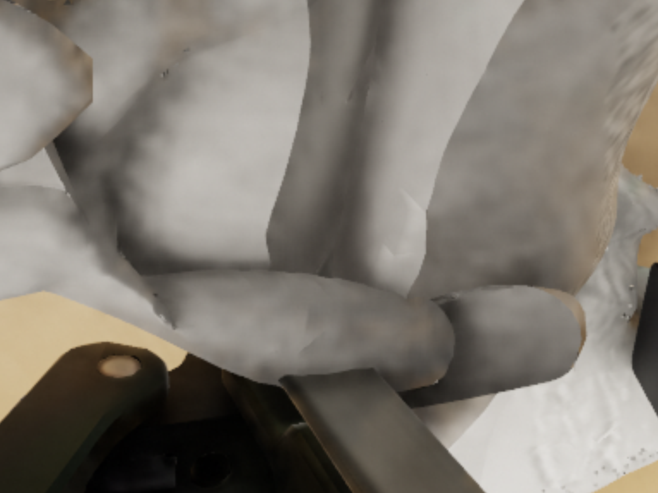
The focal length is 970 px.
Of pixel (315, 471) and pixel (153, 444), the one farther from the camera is pixel (153, 444).
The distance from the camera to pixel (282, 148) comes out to 9 cm.
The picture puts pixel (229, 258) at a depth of 10 cm.
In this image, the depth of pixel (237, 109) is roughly 9 cm.
